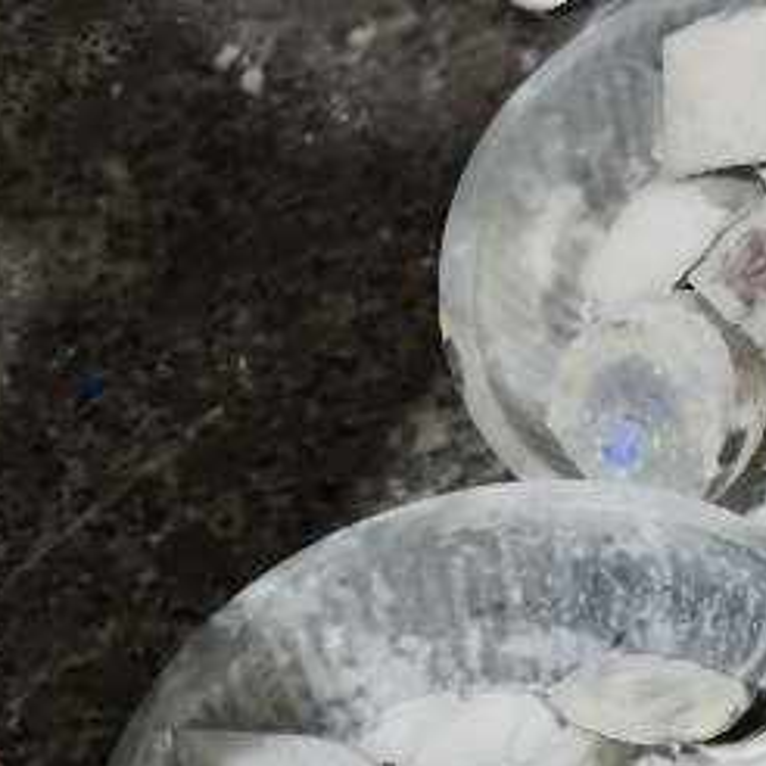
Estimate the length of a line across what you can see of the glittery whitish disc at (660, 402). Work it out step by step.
Physical size ≈ 4.8 cm
Edge pixels: (588, 330), (737, 479)
Apparent size = sqrt((737 - 588)^2 + (479 - 330)^2) = 211 px
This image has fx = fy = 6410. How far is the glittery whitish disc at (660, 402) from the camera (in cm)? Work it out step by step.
Depth = focal length * physical size / apparent size = 6410 * 4.8 / 211 = 145.8 cm
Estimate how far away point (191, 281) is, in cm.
152.7
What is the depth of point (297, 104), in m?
1.56
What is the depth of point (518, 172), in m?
1.47
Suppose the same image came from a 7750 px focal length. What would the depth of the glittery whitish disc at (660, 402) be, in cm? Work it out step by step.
Depth = focal length * physical size / apparent size = 7750 * 4.8 / 211 = 176.3 cm
